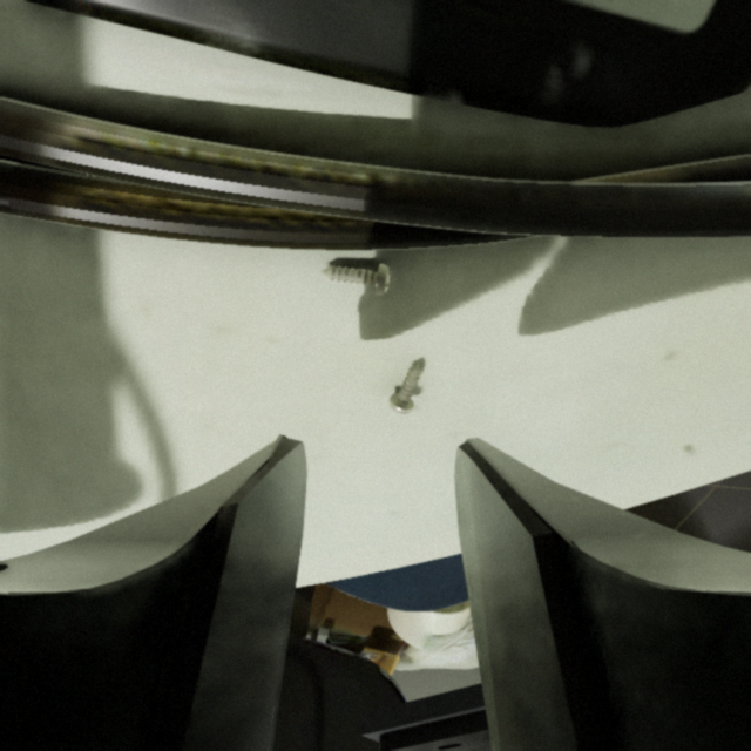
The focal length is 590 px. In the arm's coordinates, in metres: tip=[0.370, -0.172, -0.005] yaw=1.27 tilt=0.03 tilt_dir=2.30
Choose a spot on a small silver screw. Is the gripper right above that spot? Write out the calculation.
Small silver screw: at (405, 394)
Where the gripper would land: (374, 329)
Error right in the picture ≈ 0.008 m
Error up in the picture ≈ -0.017 m
Picture right, in the arm's axes = (cos(yaw), sin(yaw)) = (cos(1.27), sin(1.27)) = (0.296, 0.955)
Picture up, in the arm's axes = (-sin(yaw), cos(yaw)) = (-0.955, 0.296)
Move = error right · picture right + error up · picture up = 0.008 · (0.296, 0.955) + (-0.017) · (-0.955, 0.296) = (0.019, 0.003) m
Goal = tip + move = (0.370, -0.172) + (0.019, 0.003) = (0.389, -0.169) m
Distance to move = √(0.019² + 0.003²) = 0.019 m
Lined up (within 0.02 m)? 0.019 < 0.02, so yes
